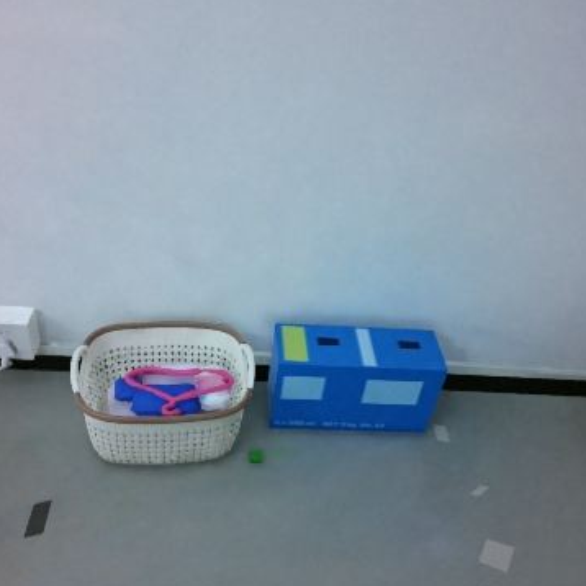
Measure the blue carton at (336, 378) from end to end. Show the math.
Physical size: about 31.8 cm
Edges: (268, 375), (443, 383)
Apparent size = sqrt((443 - 268)^2 + (383 - 375)^2) = 175 px
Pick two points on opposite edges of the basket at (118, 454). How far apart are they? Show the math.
Physical size: about 28.9 cm
Edges: (73, 392), (252, 392)
Apparent size = 252 - 73 = 179 px
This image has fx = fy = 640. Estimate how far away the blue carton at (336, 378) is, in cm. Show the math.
Distance = focal length * physical size / apparent size = 640 * 31.8 / 175 = 116.3 cm
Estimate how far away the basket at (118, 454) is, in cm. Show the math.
Distance = focal length * physical size / apparent size = 640 * 28.9 / 179 = 103.3 cm
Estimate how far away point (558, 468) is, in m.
1.22
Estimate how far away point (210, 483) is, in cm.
110.9
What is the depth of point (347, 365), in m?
1.13
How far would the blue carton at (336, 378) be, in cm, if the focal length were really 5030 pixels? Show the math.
Distance = focal length * physical size / apparent size = 5030 * 31.8 / 175 = 914.0 cm
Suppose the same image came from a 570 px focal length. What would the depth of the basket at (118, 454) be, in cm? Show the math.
Distance = focal length * physical size / apparent size = 570 * 28.9 / 179 = 92.0 cm
